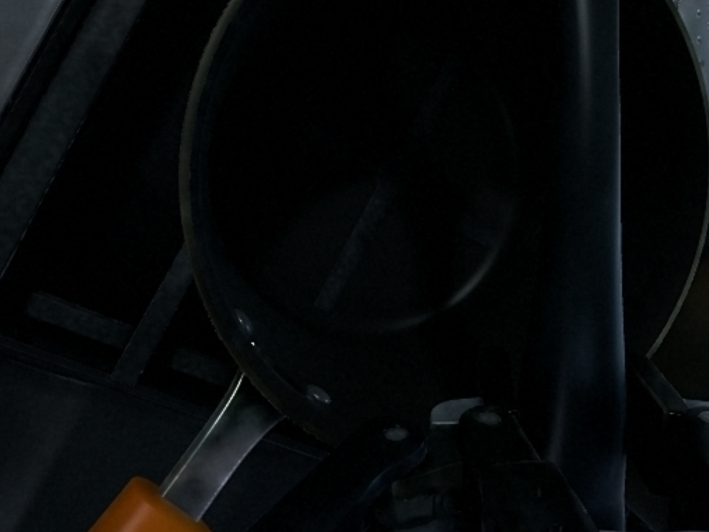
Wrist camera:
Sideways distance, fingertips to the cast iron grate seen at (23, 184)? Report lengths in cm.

Left by 18.0 cm.

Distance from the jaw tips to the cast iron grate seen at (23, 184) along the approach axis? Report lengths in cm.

Around 7.3 cm.

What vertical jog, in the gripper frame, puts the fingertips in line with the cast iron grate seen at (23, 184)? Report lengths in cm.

Up by 4.4 cm.

